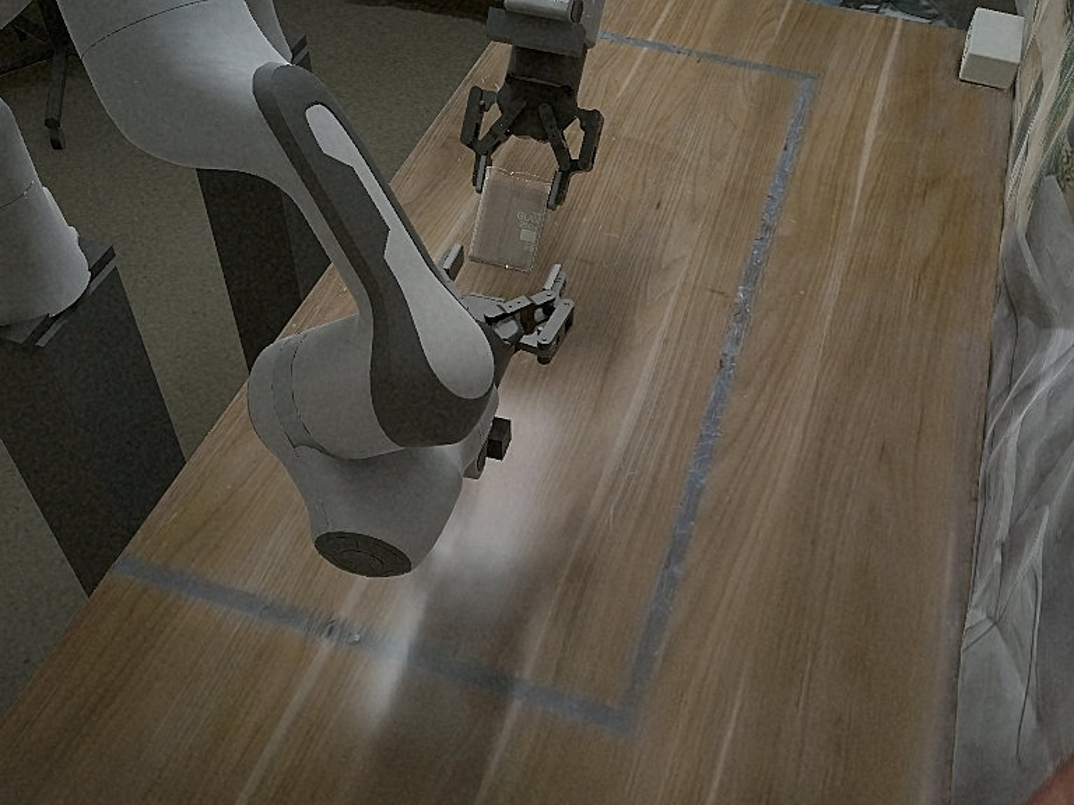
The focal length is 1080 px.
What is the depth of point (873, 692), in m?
0.916
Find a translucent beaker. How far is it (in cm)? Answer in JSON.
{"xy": [508, 227], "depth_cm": 106.6}
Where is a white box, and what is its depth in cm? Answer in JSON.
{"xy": [999, 45], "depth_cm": 152.9}
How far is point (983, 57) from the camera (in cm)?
151.2
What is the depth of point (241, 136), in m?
0.654
